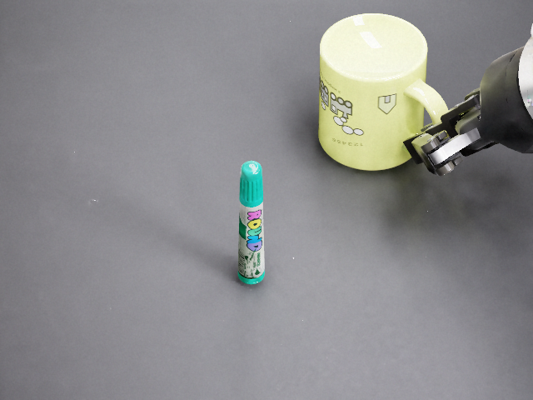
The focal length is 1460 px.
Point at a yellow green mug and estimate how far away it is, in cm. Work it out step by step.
Pixel: (382, 110)
Opposite edges: (382, 169), (385, 14)
Apparent span = sqrt((385 - 382)**2 + (169 - 14)**2) = 155 px
Real span ~ 12.4 cm
Depth = focal length * real span / apparent span = 1460 * 12.4 / 155 = 116.8 cm
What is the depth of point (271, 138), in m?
1.211
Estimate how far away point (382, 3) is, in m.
1.334
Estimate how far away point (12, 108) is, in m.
1.233
